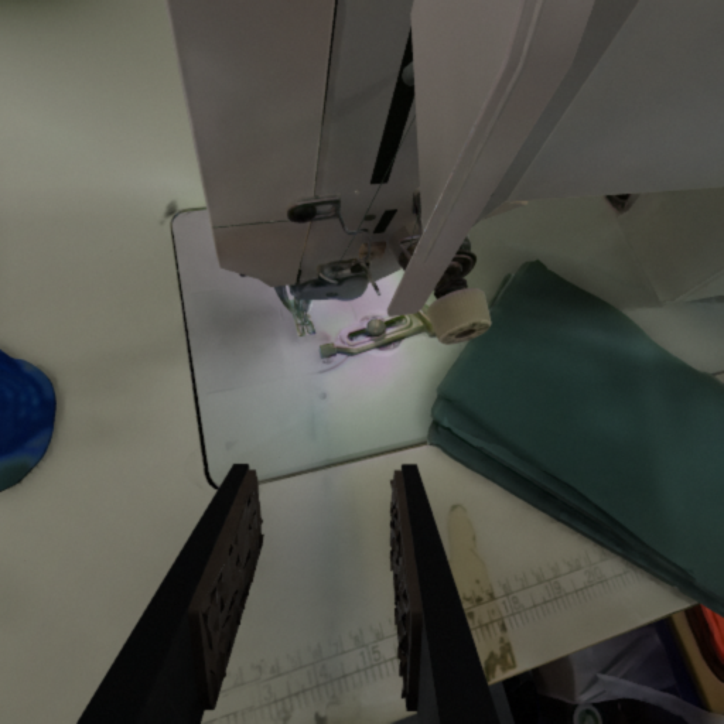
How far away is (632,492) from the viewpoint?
0.865 ft

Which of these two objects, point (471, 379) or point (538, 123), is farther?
point (471, 379)

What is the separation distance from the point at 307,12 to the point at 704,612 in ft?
2.054

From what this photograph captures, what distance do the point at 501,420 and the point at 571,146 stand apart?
0.528 ft

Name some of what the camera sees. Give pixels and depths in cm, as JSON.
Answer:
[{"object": "tan board", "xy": [682, 632], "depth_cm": 48.1}, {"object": "small beige cylinder", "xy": [453, 327], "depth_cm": 15.1}]

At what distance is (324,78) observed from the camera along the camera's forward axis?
10.1 cm

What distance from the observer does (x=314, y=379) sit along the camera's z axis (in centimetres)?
27.0

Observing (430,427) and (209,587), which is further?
(430,427)

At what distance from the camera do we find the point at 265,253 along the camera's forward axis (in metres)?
0.163

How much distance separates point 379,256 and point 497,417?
0.442 feet

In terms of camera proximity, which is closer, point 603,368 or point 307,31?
point 307,31

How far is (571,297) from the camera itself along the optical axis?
307 mm

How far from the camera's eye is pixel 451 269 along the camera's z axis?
0.160 meters

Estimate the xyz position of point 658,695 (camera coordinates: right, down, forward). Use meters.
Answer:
(0.328, 0.369, 0.516)

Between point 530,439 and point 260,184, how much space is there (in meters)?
0.209

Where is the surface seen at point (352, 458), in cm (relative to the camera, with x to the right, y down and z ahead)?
(-0.5, 5.3, 25.7)

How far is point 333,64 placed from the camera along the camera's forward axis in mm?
99

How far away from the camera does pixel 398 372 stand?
281mm
